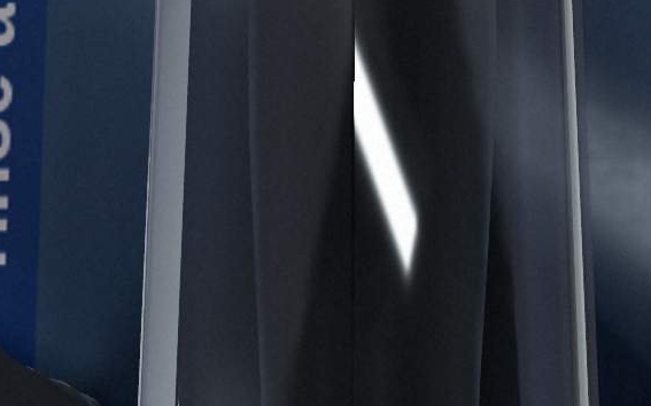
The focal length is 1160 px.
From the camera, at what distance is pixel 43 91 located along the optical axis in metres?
0.09

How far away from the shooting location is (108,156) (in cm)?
8.8

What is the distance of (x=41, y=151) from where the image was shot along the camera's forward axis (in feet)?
0.29

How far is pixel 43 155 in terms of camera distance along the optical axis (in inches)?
3.49

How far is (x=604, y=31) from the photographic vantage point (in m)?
0.09

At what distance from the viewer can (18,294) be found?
0.09 meters
